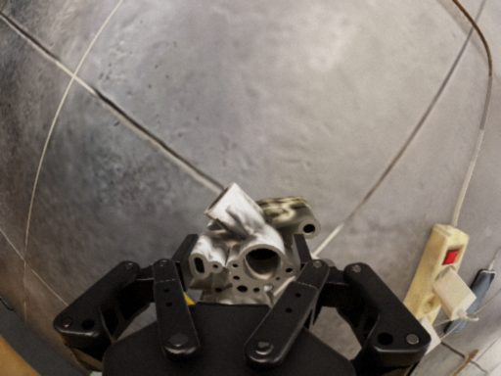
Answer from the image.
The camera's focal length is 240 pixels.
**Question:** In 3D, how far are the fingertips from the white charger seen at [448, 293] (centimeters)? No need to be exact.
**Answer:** The gap is 29cm.

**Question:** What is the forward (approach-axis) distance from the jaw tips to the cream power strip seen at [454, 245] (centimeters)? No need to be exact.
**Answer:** Close to 8cm.

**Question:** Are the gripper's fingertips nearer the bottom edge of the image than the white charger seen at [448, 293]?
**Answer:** No.

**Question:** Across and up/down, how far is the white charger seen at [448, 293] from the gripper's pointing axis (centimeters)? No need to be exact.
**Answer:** The sideways and vertical offset from the gripper's axis to the white charger seen at [448, 293] is 27cm to the right and 11cm down.

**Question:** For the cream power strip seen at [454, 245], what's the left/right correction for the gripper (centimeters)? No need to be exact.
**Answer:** 28cm to the right.

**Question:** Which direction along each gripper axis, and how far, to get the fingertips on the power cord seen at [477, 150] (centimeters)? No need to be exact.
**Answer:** You'd move 31cm to the right, 7cm up and 9cm forward.

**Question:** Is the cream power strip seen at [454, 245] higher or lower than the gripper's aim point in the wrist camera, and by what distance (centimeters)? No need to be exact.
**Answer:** I'd say 6cm down.

